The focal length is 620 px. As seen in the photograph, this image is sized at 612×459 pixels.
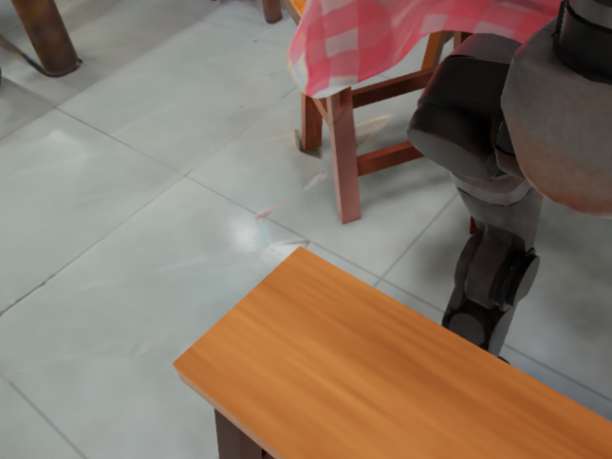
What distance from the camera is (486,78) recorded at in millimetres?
482

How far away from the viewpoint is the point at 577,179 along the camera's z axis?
1.373 feet

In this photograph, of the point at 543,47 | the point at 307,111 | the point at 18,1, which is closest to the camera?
the point at 543,47

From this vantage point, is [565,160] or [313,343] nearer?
[565,160]

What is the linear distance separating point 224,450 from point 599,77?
0.566 meters

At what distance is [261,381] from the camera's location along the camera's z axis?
616 millimetres

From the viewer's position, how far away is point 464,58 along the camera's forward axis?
19.88 inches

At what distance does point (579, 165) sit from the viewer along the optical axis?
410mm

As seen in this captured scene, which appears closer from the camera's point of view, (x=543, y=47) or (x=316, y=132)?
(x=543, y=47)

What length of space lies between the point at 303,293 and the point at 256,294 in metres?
0.052

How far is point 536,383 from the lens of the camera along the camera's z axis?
0.574 meters

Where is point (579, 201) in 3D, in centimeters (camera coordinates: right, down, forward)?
(18.9, -1.9, 43.0)

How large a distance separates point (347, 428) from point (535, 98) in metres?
0.332

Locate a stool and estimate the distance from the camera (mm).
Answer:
(270, 9), 2017 mm

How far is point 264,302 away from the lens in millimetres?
686

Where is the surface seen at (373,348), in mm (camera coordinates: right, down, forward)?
(67, 119, 625)

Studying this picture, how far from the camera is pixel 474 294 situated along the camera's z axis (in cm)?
76.9

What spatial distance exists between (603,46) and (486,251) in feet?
1.340
